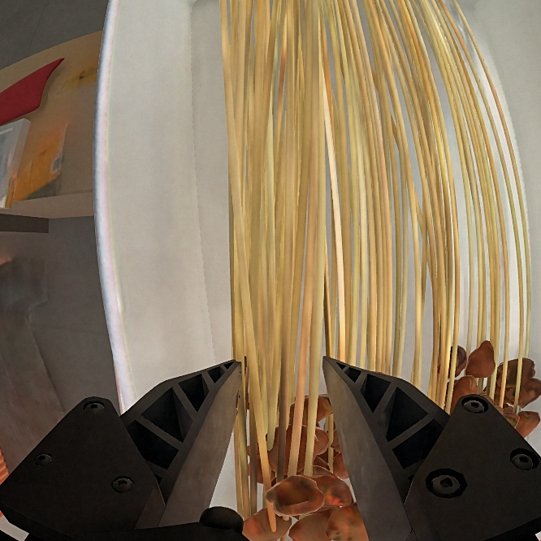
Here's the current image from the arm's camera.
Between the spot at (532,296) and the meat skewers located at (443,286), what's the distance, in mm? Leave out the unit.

90

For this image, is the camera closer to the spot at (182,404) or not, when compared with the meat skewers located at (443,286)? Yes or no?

Yes.

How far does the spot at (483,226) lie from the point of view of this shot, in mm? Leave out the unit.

159

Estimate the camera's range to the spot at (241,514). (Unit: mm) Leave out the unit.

118

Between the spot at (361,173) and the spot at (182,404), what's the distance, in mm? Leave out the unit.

119

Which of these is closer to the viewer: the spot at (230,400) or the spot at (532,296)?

spot at (230,400)

